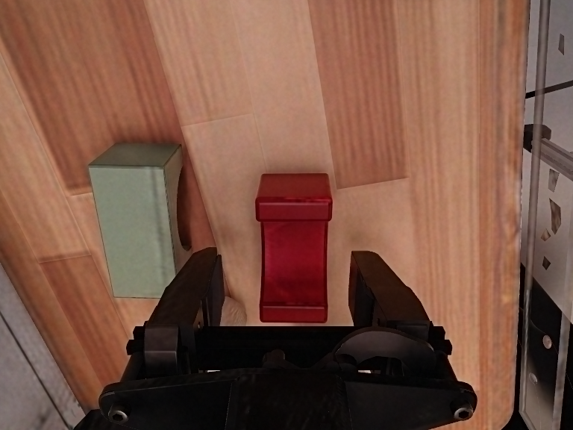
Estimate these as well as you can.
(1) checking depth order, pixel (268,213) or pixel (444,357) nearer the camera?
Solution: pixel (444,357)
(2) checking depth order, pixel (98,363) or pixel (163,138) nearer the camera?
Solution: pixel (163,138)
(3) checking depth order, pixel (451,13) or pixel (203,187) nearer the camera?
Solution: pixel (451,13)
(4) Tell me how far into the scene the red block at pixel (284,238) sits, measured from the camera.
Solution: approximately 0.194 metres
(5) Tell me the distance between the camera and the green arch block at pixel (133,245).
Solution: approximately 0.177 metres
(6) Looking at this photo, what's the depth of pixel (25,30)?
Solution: approximately 0.170 metres
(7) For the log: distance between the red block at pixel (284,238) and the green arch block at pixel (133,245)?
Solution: approximately 0.063 metres
